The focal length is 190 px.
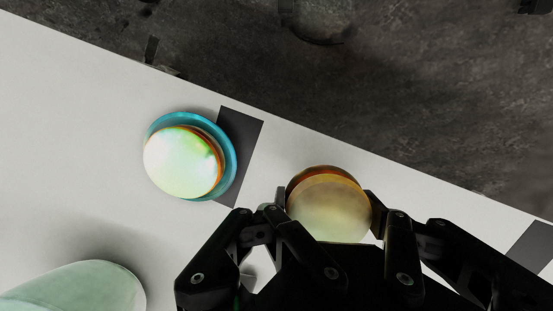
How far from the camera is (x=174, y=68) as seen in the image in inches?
36.88

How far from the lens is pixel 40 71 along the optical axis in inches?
7.71

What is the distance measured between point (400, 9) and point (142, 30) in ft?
3.86

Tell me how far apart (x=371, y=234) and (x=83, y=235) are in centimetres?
36.0

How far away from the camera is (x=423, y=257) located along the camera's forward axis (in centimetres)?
11.0

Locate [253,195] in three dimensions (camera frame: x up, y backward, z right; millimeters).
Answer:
(-46, -218, -26)

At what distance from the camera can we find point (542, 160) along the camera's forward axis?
953 millimetres

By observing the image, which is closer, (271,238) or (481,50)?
(271,238)

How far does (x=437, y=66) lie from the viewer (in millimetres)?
873

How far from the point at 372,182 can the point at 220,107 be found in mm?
179

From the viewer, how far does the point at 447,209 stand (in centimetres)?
20.9

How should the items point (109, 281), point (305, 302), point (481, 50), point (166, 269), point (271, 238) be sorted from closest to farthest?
1. point (305, 302)
2. point (271, 238)
3. point (109, 281)
4. point (166, 269)
5. point (481, 50)

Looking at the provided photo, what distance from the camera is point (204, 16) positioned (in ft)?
2.87

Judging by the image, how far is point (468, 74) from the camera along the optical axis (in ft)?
2.87

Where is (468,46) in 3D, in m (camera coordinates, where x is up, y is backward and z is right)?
(0.486, -0.847, 0.857)

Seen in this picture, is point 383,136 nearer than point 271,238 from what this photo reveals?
No

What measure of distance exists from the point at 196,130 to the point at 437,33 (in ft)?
3.78
